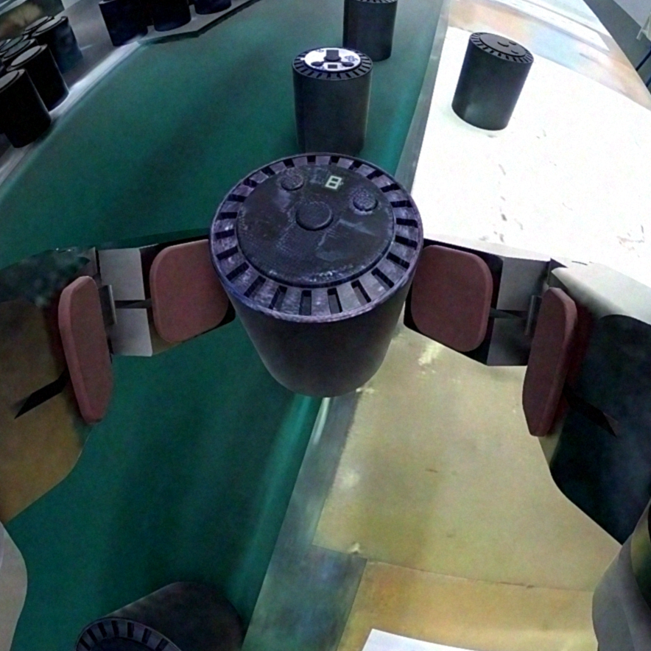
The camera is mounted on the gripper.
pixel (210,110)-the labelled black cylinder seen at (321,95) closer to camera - The labelled black cylinder seen at (321,95)
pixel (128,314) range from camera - 10.4 centimetres
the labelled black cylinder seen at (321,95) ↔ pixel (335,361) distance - 21.7 centimetres
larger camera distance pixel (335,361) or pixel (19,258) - Pixel (19,258)
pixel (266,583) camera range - 17.2 centimetres
